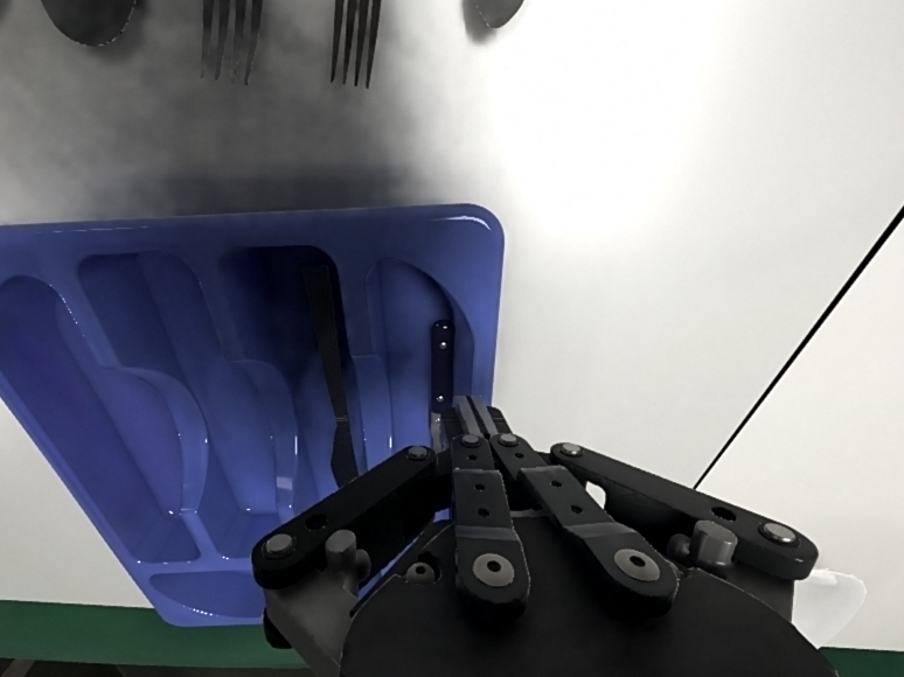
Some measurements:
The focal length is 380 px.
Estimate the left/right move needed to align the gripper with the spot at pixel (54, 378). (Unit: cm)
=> left: 24.2 cm
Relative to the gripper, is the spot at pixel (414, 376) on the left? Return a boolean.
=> true
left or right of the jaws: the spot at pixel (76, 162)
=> left
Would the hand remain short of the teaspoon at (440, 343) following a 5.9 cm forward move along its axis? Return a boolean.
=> true
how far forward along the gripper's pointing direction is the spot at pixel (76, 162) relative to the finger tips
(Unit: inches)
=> 2.9 in
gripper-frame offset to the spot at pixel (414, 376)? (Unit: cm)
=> left: 1.9 cm, down: 1.6 cm, forward: 9.6 cm
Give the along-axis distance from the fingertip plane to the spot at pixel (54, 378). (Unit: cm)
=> 7.5 cm
